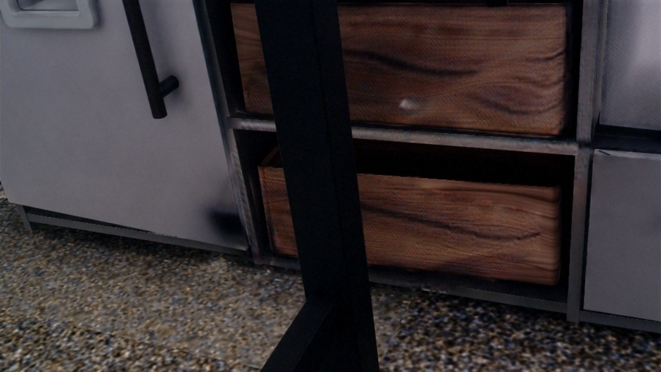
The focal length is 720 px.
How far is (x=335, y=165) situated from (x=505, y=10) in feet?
0.694

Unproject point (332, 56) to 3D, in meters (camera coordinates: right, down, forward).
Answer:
(0.001, -0.074, 0.414)

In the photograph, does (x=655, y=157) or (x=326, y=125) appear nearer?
(x=326, y=125)

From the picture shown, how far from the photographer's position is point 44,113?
78.9cm

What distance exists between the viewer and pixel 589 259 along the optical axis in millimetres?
611

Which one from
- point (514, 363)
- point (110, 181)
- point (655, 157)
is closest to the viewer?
point (655, 157)

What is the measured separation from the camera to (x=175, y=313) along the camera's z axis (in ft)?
2.433

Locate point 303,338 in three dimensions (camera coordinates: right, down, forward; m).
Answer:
(-0.017, 0.094, 0.448)

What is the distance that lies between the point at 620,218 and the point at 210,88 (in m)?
0.378

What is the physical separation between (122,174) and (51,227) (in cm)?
20.3

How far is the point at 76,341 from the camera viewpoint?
721 mm

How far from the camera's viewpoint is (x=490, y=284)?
0.690 meters

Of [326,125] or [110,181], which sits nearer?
[326,125]

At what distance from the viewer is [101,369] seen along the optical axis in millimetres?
682

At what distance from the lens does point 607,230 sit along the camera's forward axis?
0.590 meters

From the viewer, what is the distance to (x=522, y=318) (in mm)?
673

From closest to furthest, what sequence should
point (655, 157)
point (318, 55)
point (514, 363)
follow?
1. point (318, 55)
2. point (655, 157)
3. point (514, 363)

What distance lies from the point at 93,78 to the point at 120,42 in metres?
0.062

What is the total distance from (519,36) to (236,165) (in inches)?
12.23

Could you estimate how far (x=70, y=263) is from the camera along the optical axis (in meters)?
0.848

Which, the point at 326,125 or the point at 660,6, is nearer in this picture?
the point at 326,125

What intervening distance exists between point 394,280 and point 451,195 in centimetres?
11.5

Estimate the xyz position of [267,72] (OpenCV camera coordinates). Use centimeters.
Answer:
(-3.6, -6.5, 41.4)
